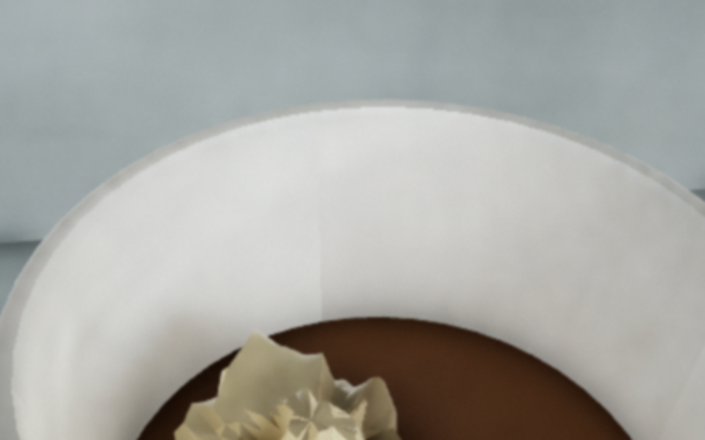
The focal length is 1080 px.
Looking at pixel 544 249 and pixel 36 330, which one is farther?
pixel 544 249

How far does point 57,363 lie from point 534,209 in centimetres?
5.8

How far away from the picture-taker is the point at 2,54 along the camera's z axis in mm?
222

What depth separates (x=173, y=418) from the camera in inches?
5.12

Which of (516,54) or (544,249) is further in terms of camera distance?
(516,54)

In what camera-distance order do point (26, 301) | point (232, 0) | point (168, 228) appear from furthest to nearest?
point (232, 0)
point (168, 228)
point (26, 301)

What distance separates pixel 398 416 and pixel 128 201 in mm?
42

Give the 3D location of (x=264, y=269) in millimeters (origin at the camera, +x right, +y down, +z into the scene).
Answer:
(-11, 6, 136)

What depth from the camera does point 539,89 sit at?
248 mm

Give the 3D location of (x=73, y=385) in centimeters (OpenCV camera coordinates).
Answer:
(-2.9, 1.7, 11.1)

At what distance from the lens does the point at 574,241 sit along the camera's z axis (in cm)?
12.9

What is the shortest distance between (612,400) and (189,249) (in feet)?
0.178

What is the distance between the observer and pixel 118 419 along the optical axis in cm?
12.3

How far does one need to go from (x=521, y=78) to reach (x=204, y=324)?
0.133 meters

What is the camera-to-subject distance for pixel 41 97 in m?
0.229

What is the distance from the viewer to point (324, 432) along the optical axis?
98mm

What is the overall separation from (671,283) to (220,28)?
0.132m

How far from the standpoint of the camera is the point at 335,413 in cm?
10.1

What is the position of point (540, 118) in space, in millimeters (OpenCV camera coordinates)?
(44, -24, 253)

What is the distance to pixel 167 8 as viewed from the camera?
0.725 feet

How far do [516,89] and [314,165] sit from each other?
12.6 cm

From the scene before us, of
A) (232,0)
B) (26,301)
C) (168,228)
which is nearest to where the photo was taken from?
(26,301)

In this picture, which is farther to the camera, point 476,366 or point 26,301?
point 476,366
